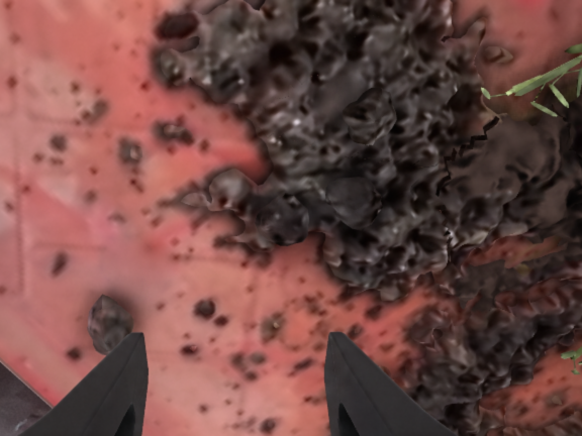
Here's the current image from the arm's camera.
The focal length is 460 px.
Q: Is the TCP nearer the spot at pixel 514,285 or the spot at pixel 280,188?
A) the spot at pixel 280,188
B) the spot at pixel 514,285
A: A
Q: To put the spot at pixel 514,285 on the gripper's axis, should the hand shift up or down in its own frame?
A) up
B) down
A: B
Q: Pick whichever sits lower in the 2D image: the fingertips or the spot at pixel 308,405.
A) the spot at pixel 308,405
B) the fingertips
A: A
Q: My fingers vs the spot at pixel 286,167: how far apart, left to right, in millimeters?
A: right 18mm
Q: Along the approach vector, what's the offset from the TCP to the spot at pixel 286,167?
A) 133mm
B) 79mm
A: B
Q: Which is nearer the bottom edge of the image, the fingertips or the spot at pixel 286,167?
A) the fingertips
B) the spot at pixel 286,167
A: A
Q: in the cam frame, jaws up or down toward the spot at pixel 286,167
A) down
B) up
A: B
